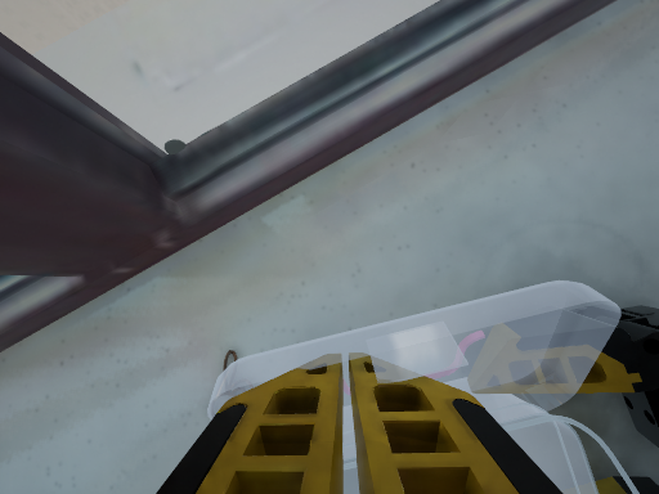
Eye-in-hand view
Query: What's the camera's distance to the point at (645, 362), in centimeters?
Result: 10.7
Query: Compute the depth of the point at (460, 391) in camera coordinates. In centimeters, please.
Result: 6.2
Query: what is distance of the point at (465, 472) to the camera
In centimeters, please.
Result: 4.2
